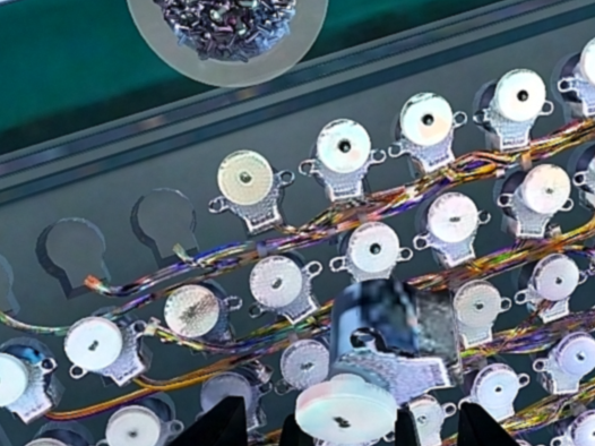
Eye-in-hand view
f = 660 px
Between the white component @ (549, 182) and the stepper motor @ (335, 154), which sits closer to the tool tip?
the stepper motor
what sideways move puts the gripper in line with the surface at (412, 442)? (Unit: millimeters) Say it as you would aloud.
twelve millimetres right
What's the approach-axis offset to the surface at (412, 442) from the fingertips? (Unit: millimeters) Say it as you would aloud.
nineteen millimetres
